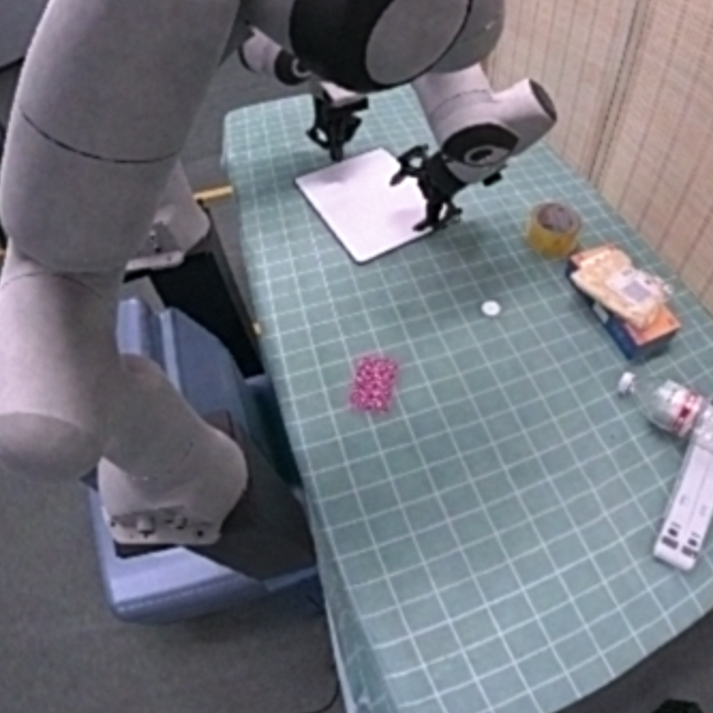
the clear plastic bottle located at (690, 418) distance from viewpoint - 52.3 centimeters
est. distance the yellow tape roll located at (570, 225) to the long white strip located at (675, 547) - 58.5 centimeters
camera range to the yellow tape roll located at (570, 225) - 79.1 centimeters
measured depth of the point at (679, 420) - 53.4 centimeters
the playing card located at (380, 388) z distance from camera - 67.8 centimeters
the point at (375, 80) distance to camera - 20.8 centimeters
Distance (the playing card located at (380, 388), the clear plastic bottle located at (690, 418)) - 43.1 centimeters
the long white strip located at (675, 547) vs the point at (155, 114) closest - The point at (155, 114)
